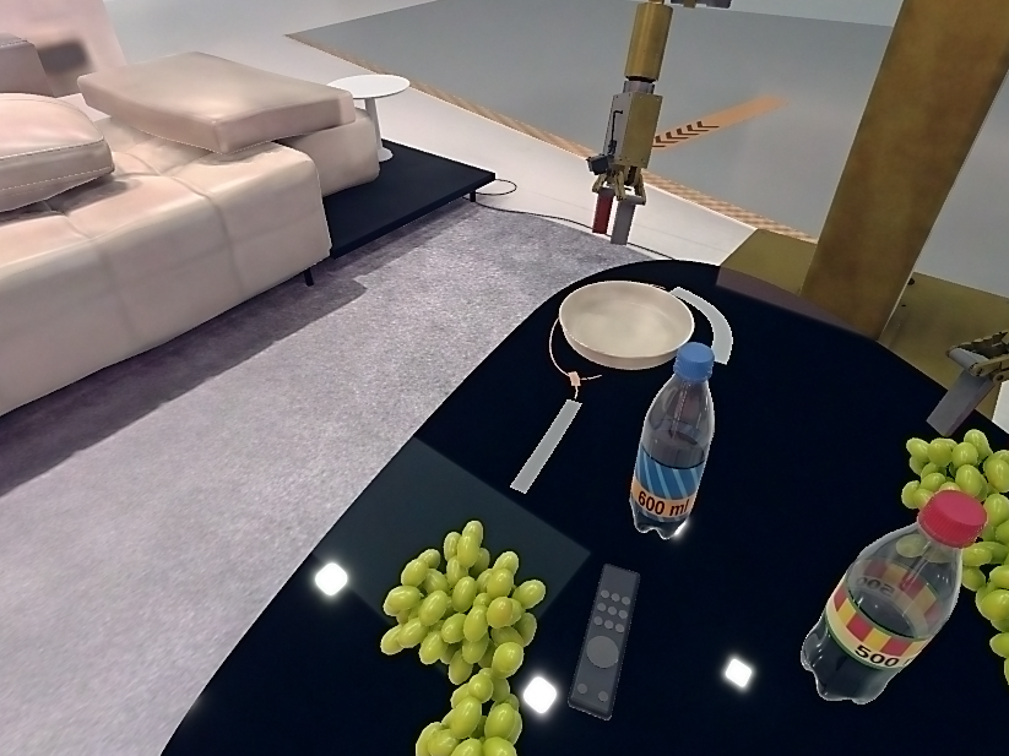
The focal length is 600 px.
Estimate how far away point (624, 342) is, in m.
0.884
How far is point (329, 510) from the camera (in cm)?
112.1
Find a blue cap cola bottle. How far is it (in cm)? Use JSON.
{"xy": [661, 510], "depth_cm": 58.5}
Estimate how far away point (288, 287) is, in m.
1.737
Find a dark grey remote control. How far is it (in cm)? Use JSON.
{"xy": [616, 629], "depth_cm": 54.0}
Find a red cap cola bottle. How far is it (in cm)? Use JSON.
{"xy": [849, 640], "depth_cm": 44.4}
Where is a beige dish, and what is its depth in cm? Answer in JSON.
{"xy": [605, 327], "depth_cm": 91.3}
